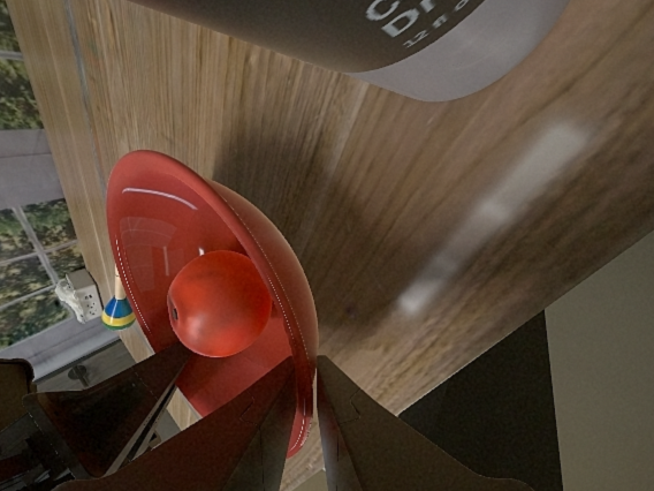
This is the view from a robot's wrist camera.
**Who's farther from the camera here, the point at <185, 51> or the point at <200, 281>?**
The point at <185, 51>

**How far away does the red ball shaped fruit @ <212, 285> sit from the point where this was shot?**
About 120 mm

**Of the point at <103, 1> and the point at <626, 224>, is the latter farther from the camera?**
No

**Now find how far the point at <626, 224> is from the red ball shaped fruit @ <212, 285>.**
About 155 mm

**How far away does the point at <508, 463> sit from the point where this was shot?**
About 283 mm

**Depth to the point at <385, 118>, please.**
About 115 mm

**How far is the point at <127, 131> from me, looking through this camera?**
About 269 mm

